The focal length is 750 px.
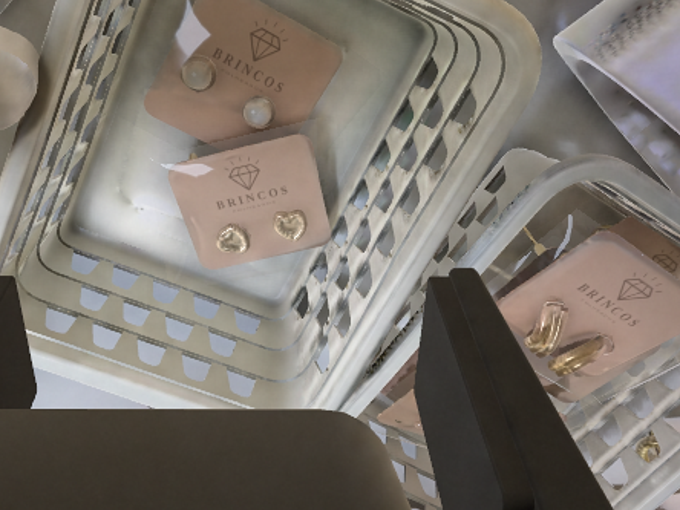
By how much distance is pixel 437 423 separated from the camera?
0.343 ft

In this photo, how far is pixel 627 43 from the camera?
0.198 metres

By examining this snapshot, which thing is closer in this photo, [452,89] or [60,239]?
[452,89]

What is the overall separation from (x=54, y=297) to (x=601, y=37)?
18.4 centimetres

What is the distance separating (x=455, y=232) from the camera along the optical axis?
272 millimetres

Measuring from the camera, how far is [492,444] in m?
0.082

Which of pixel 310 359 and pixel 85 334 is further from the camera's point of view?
pixel 310 359

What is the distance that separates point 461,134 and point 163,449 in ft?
0.646

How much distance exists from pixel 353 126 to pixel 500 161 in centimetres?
5.5

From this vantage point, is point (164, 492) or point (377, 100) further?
point (377, 100)

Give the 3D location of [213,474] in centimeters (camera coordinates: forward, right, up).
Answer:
(2.5, -0.4, -0.7)

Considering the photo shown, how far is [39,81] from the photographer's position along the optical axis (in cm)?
18.6

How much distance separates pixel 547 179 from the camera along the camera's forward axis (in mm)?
215

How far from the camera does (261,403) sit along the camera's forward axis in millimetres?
254

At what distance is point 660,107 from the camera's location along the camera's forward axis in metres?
0.184

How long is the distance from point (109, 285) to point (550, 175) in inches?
5.94

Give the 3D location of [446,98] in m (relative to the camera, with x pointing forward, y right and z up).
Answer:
(0.228, 0.032, 0.047)
